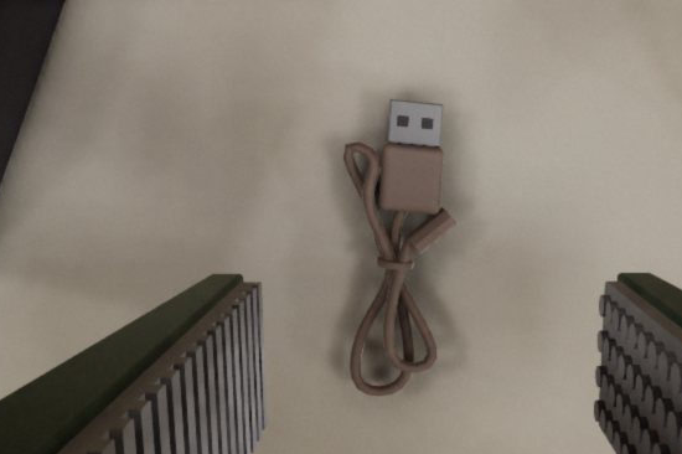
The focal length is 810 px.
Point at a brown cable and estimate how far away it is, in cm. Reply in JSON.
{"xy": [411, 135], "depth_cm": 18.0}
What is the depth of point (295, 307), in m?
0.197
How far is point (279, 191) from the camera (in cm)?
19.1
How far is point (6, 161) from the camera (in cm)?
18.7
